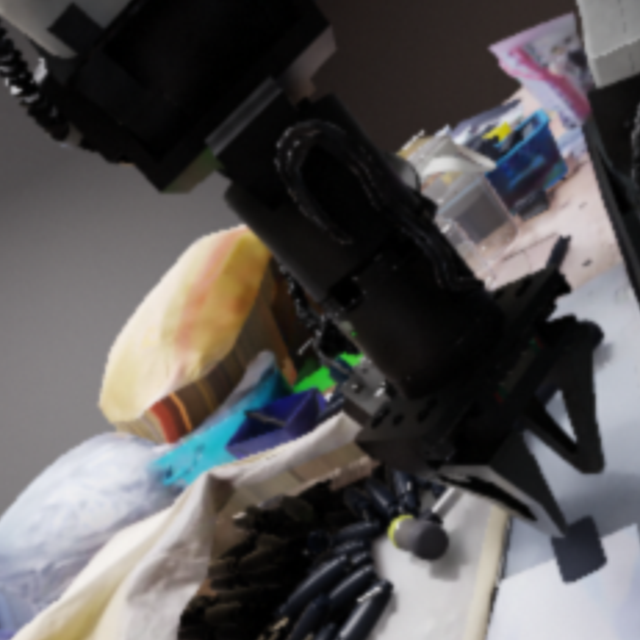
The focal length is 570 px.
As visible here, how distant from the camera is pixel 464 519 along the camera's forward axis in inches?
13.89

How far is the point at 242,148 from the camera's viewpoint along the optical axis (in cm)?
19.3

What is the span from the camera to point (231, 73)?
0.722ft

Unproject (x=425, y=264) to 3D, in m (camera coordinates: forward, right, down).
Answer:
(0.205, 0.039, -0.018)

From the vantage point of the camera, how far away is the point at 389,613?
33.2cm

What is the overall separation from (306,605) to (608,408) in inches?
9.67

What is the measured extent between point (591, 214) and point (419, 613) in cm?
52.9

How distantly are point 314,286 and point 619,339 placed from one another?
28.2 centimetres

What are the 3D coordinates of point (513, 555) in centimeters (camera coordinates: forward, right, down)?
(29.5, 11.1, 13.7)

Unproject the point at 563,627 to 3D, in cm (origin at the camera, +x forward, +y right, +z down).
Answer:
(22.8, 11.3, 14.4)

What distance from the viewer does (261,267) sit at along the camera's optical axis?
0.966m

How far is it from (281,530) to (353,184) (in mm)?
410

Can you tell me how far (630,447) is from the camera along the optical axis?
29.3 cm

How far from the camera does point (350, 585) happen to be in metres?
0.365

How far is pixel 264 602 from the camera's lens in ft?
1.419

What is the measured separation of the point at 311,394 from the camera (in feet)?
2.636

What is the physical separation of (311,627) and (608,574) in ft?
0.658
